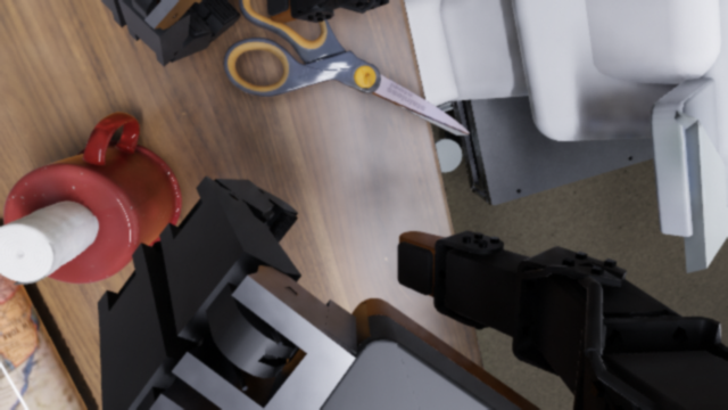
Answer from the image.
Query: What distance is the small white cylinder seen at [38, 249] from the camera at? Write numbers in words.
Result: twenty-three centimetres
Query: Tell me which of point [247, 287] and the scissors seen at [323, 54] sits nearer to the lens.
Result: point [247, 287]
Query: Could you figure out which of point [159, 221] and point [681, 246] is farther away?
Result: point [681, 246]
Query: Which sits further from the lens, point [347, 390] or point [342, 303]?
Result: point [342, 303]
Query: Distance of the scissors seen at [323, 54] relative to the small white cylinder seen at [38, 249]? Write numbers in words.
Result: twenty-two centimetres
Query: Could you work out the distance between point [159, 221] and point [342, 303]? Write numbers in words.
Result: seventeen centimetres
